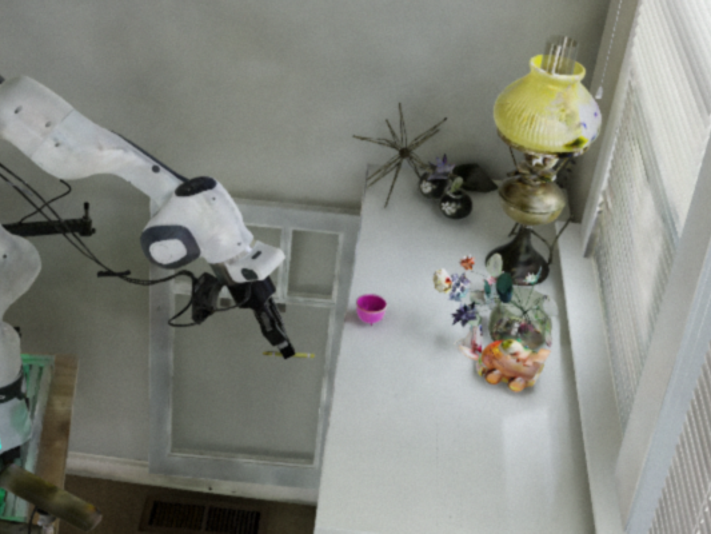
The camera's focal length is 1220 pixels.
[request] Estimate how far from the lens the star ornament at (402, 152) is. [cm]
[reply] 261 centimeters
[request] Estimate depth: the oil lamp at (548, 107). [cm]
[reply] 220 centimeters
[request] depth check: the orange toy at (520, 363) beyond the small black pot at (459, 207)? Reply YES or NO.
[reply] NO
